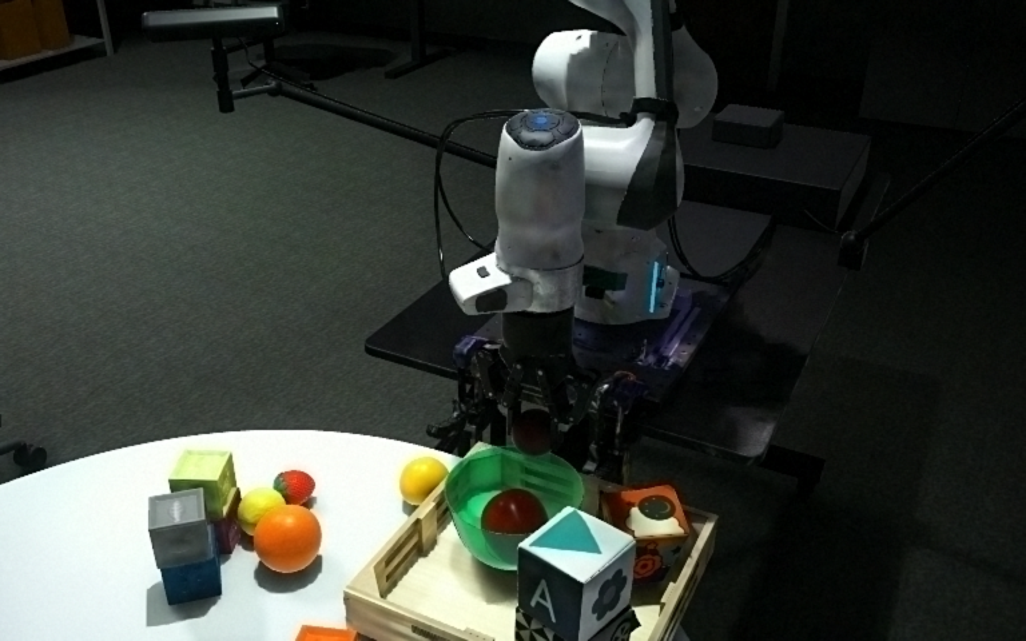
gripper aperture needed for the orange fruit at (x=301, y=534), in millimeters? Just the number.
71
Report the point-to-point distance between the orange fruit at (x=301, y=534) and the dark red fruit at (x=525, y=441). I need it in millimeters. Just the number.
257
